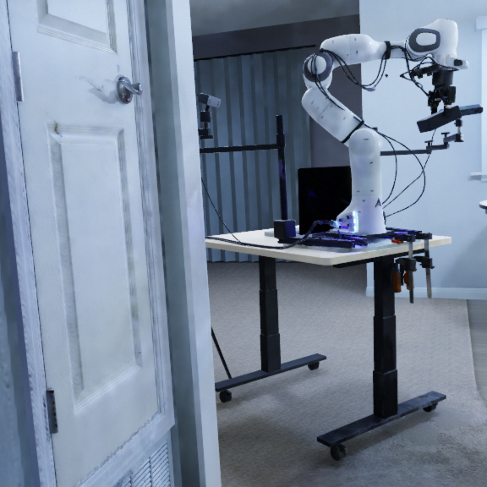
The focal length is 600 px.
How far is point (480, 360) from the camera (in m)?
3.110
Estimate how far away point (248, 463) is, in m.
2.170
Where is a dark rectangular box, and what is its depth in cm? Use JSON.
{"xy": [432, 123], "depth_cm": 219.9}
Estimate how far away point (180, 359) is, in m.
1.734
